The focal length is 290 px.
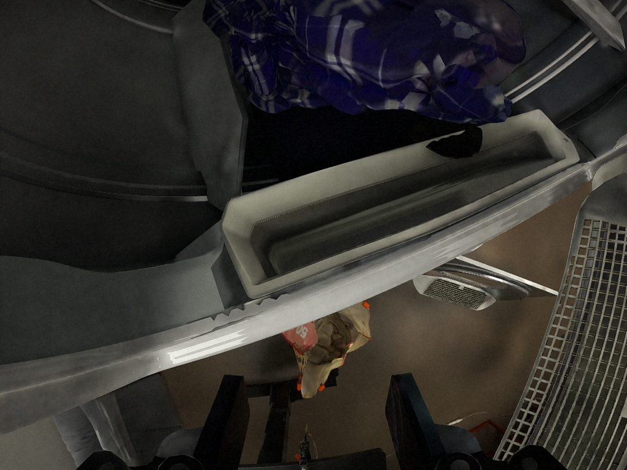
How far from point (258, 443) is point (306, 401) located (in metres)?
0.446

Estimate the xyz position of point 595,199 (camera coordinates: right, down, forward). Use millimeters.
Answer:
(282, -36, 187)

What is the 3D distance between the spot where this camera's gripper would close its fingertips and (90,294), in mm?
131

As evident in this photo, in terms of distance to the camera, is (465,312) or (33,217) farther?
(465,312)

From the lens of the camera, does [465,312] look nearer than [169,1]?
No

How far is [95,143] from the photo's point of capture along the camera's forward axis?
21.6cm

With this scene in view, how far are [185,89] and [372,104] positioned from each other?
11.54 inches

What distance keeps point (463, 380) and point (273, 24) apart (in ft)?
6.759

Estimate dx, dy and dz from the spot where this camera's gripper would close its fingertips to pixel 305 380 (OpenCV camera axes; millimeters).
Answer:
(-38, 646, 1164)

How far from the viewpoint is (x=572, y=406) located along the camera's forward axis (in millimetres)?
134

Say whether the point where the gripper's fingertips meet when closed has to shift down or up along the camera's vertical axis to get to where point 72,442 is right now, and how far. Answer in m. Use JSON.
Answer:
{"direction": "down", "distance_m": 0.902}

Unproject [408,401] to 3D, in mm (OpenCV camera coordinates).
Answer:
(29, 51, 74)

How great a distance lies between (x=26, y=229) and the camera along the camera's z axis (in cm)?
12.9

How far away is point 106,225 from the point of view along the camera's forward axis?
20.3 cm

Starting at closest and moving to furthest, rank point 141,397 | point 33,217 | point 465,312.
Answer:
1. point 33,217
2. point 141,397
3. point 465,312

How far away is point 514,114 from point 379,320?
4.864ft

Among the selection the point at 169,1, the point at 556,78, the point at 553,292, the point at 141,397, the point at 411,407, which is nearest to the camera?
the point at 411,407

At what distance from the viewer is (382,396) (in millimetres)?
1538

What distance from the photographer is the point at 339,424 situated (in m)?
1.496

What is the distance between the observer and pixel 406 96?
173 millimetres

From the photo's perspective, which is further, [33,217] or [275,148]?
[275,148]

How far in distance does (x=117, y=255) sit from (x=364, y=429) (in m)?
1.823

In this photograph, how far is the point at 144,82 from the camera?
297 millimetres

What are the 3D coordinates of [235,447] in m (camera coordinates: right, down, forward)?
(-0.024, 0.064, 0.068)

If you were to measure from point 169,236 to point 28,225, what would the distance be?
5.55 inches

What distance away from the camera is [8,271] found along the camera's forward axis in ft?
0.242

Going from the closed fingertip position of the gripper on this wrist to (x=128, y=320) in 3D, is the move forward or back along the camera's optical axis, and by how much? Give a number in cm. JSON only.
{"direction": "forward", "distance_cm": 4.5}
